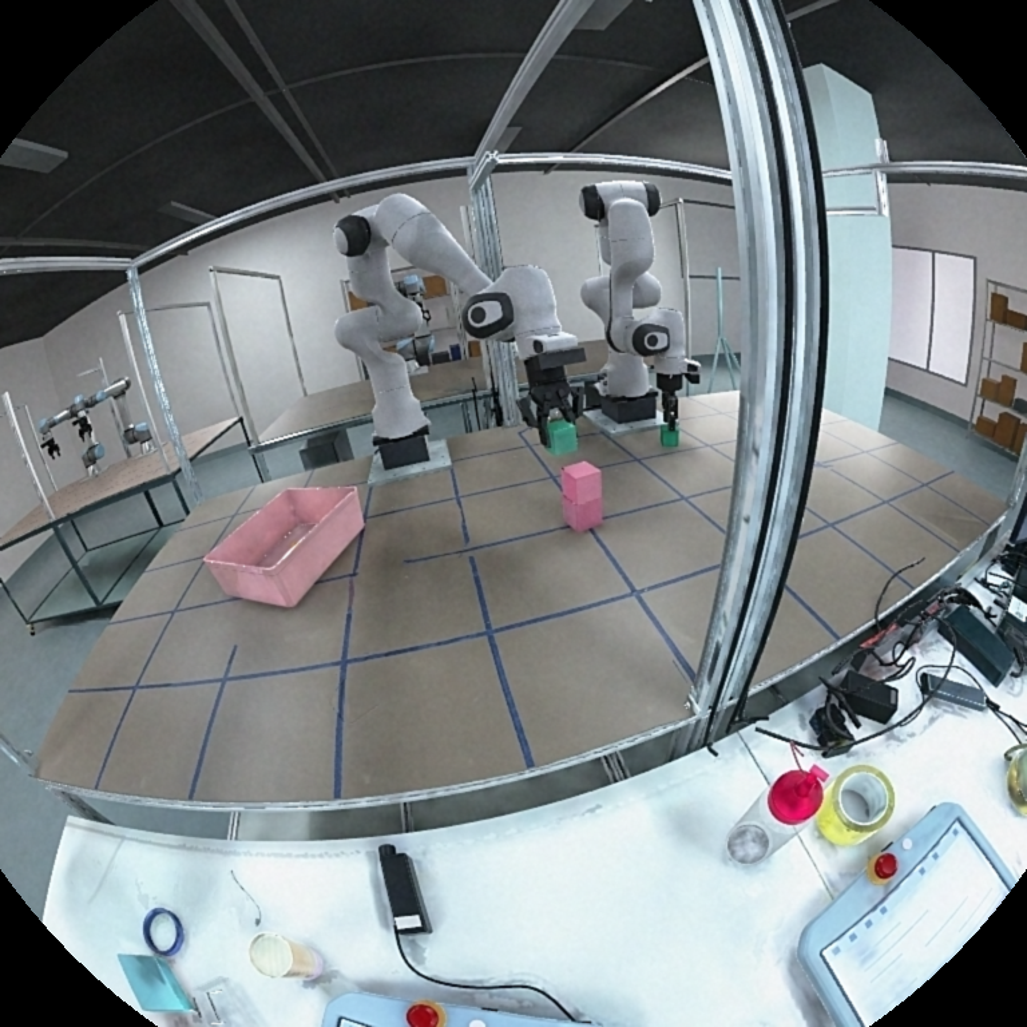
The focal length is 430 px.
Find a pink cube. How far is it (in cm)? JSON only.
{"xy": [581, 475], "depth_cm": 80.1}
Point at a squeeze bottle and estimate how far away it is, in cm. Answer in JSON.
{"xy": [786, 800], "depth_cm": 26.7}
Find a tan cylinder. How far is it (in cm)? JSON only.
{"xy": [296, 947], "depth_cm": 24.6}
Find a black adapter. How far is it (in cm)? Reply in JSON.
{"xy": [401, 897], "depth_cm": 33.6}
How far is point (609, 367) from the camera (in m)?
1.305
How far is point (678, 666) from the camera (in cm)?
53.1
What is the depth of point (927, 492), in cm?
76.6
